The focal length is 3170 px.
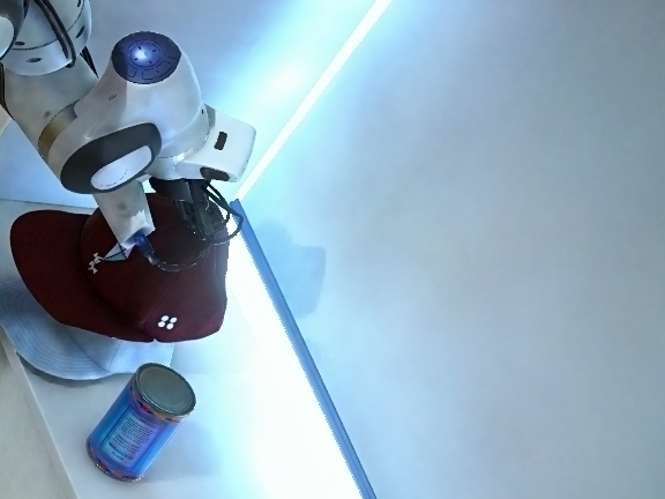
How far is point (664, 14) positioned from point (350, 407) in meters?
0.632

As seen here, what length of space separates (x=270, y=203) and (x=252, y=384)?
0.236 meters

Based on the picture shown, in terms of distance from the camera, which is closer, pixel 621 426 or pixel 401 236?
pixel 621 426

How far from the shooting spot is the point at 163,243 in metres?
3.492

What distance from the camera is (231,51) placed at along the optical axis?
3628 millimetres

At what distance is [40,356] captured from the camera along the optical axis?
3.478 metres

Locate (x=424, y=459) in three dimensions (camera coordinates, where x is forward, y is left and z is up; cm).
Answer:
(350.6, -10.1, -23.1)

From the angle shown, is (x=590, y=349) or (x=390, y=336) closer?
(x=590, y=349)

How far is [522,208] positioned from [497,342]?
14.7cm

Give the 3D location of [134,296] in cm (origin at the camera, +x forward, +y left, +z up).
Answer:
(348.0, 21.7, -5.1)

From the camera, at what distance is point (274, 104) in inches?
146.99

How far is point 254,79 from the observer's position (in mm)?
3683

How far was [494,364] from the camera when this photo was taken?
3429 millimetres

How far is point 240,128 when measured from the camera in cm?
334.3

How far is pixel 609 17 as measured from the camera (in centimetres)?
334.2

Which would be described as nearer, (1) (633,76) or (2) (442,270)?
(1) (633,76)

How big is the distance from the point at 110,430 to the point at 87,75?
0.396m

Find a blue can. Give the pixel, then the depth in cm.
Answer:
(109, 445), 340.8 cm
